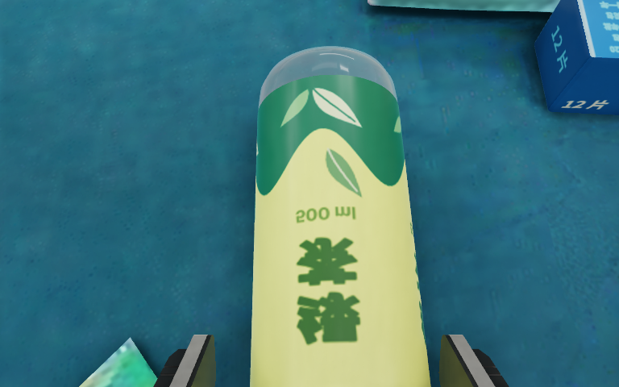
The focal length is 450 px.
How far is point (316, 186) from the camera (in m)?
0.164
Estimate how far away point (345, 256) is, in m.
0.153
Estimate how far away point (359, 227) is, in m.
0.158
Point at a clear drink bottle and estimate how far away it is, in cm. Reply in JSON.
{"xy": [338, 200], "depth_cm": 16.1}
